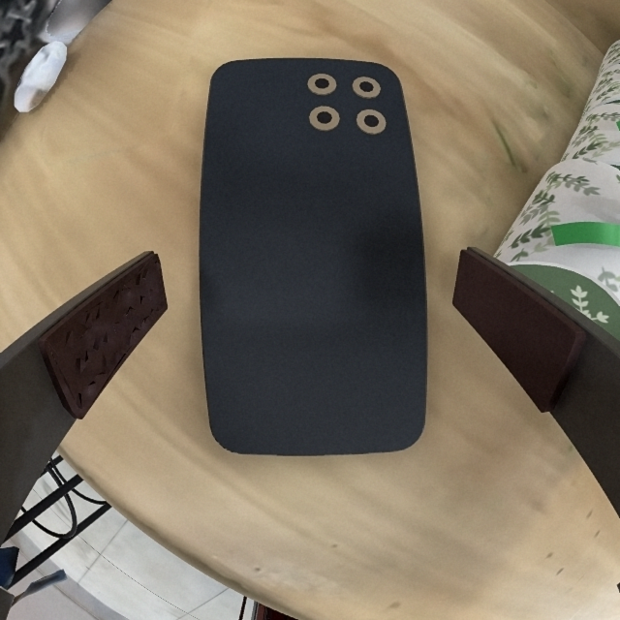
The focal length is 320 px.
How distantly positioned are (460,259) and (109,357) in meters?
0.10

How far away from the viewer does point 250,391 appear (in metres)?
0.12

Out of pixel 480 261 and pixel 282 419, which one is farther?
pixel 282 419

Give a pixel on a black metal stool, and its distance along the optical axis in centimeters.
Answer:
(88, 521), 63.9 centimeters

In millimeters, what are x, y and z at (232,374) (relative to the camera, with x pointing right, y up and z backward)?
(-29, -24, -115)

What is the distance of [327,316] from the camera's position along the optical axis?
11.4 centimetres

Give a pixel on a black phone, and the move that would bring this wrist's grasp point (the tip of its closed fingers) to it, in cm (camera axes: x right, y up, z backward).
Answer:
(309,362), offset (-0.1, -2.9, -2.0)

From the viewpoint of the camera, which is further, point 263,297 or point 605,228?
point 263,297

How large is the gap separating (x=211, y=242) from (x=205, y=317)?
0.03 metres

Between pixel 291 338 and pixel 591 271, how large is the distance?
0.11 meters

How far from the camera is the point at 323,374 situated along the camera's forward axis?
11.5 centimetres

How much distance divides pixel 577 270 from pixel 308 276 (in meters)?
0.10

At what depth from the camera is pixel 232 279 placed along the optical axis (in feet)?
0.37

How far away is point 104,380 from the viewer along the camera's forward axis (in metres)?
0.06

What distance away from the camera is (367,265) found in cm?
11.4

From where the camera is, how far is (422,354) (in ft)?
0.38

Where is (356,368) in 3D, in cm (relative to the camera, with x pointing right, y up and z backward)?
(1.7, -2.2, -11.5)

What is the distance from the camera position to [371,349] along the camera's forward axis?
115 millimetres
